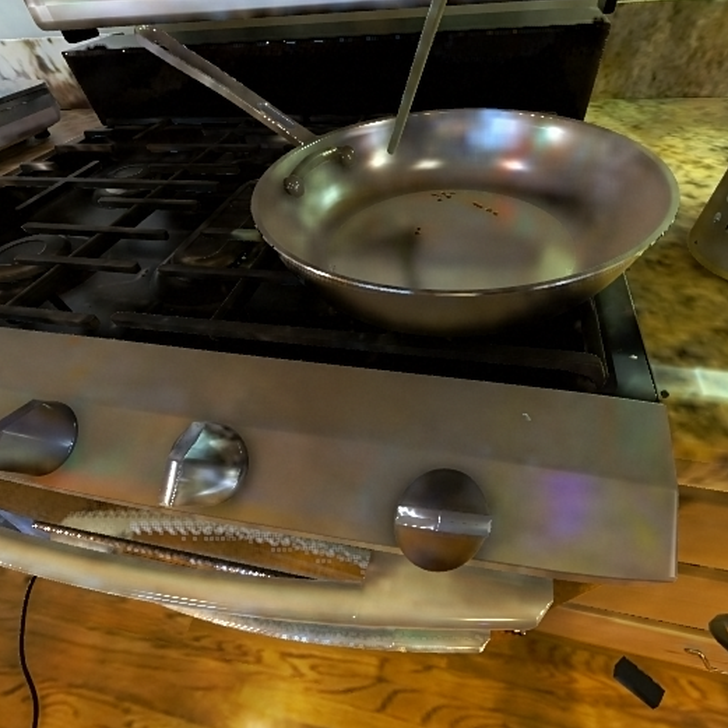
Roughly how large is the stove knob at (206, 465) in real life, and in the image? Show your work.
True size ≈ 4.8 cm
Edge pixels: (198, 505), (216, 422)
Size in the image = √((216 - 198)² + (505 - 422)²) = 85 px
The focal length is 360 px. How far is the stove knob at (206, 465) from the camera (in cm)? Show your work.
Distance = focal length × true size / size in the image = 360 × 4.8 / 85 = 20.3 cm
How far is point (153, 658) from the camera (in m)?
0.93
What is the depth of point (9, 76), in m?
0.68
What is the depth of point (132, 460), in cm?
21.8
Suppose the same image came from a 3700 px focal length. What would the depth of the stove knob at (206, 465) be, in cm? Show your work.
Distance = focal length × true size / size in the image = 3700 × 4.8 / 85 = 208.9 cm
